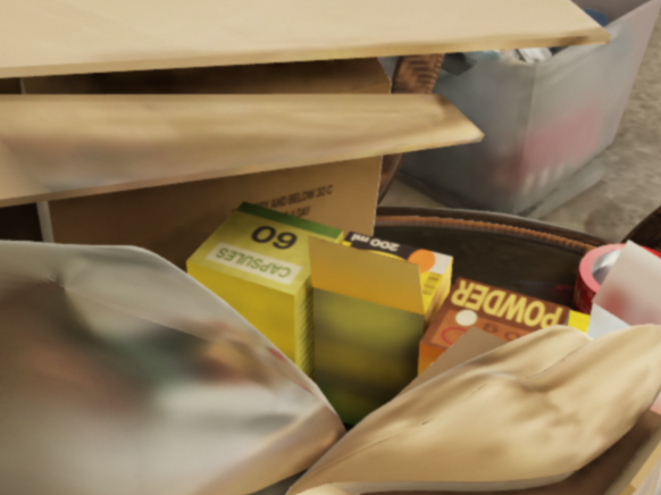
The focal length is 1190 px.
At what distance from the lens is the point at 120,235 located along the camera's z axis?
104.2 cm

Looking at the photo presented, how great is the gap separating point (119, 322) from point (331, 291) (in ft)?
0.87

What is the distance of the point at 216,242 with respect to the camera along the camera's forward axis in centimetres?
99.2

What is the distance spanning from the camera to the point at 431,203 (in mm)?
2557

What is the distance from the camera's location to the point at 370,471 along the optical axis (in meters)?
0.64

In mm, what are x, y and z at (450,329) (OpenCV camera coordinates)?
(91, 63, 900)

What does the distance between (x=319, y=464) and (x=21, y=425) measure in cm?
16.0

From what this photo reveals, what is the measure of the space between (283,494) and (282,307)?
0.881ft

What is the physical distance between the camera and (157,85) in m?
1.02

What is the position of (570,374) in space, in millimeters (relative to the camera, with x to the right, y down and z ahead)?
(139, 73, 682)

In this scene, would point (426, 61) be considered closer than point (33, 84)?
No

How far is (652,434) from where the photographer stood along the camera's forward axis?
0.69 m

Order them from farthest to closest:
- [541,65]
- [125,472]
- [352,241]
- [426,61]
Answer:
[541,65] > [426,61] > [352,241] > [125,472]

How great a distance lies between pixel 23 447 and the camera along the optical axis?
0.63 meters

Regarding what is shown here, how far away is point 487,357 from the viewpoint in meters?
0.70

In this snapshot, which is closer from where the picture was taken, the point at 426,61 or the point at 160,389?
the point at 160,389

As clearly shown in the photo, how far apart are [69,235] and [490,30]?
393 millimetres
